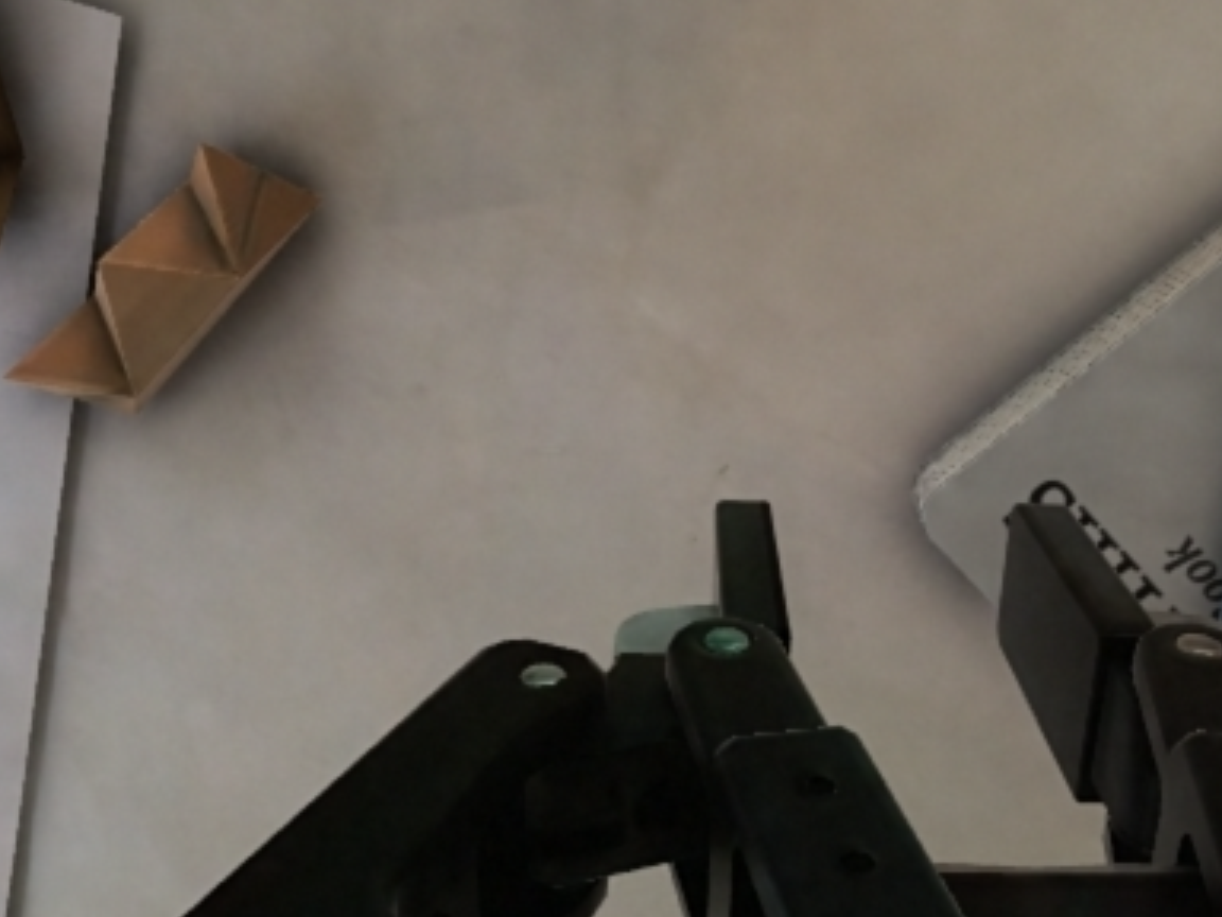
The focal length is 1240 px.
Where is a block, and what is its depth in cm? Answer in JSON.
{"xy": [243, 208], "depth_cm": 22.7}
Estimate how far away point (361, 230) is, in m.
0.245
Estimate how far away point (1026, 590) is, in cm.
15.9
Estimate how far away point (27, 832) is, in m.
0.304
